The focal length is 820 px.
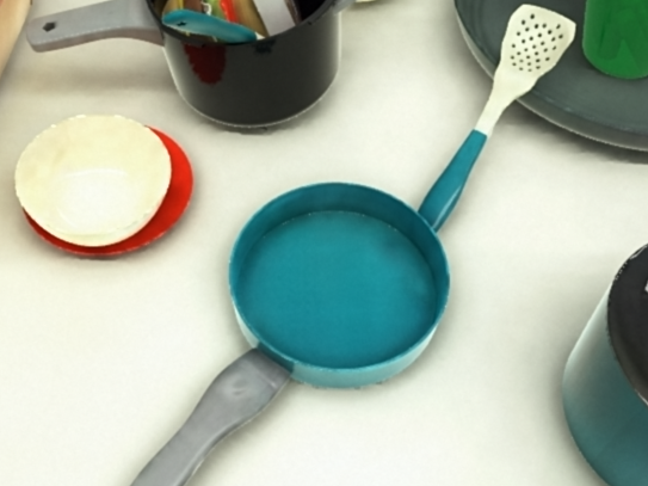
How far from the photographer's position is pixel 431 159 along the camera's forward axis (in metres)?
0.509

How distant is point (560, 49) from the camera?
49.5cm

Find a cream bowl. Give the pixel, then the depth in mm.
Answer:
(86, 177), 473 mm

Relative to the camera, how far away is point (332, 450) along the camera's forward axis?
402 mm

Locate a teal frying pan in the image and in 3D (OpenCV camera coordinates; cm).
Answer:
(304, 251), at (-1.1, 0.4, 46.0)

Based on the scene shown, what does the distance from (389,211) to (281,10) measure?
0.427 feet

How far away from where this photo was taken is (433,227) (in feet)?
1.544

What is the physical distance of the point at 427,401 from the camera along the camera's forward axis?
419mm

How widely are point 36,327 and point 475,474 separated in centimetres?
23.4

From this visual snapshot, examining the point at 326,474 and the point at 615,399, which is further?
the point at 326,474

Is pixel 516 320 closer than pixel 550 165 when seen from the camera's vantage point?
Yes

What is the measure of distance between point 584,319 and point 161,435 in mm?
230

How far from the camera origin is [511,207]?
49.1 centimetres

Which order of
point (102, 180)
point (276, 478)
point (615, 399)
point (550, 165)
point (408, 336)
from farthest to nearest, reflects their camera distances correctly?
point (550, 165)
point (102, 180)
point (408, 336)
point (276, 478)
point (615, 399)

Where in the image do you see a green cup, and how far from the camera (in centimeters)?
[642,16], 48.5 centimeters

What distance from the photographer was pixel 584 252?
0.475 m

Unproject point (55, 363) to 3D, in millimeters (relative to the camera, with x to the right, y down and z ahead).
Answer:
(-137, 61, 419)

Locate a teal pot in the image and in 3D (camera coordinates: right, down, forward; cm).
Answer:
[593,385], at (11.9, 6.3, 37.2)

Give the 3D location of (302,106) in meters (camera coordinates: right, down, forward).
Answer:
(-0.013, -0.083, 0.499)

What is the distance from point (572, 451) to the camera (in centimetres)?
40.8

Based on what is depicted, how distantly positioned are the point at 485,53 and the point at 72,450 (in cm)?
33.1
